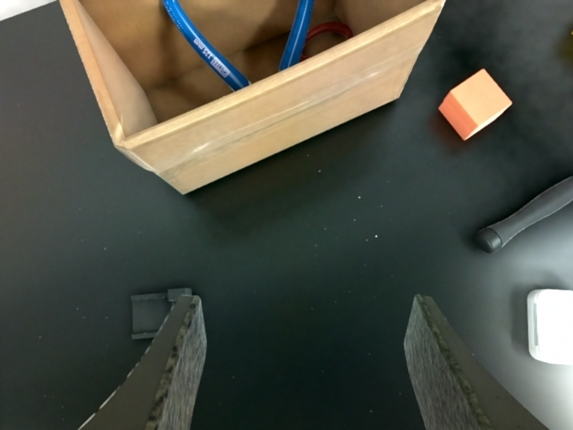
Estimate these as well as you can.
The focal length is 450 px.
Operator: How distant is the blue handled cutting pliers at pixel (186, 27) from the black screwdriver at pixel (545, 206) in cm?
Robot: 29.2
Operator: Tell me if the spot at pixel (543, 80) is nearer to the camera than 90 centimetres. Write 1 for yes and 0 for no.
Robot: 1
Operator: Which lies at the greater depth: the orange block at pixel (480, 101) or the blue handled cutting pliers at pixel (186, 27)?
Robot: orange block
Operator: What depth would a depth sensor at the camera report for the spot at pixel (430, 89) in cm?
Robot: 38.2
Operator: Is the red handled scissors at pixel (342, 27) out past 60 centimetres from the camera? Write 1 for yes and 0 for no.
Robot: 0
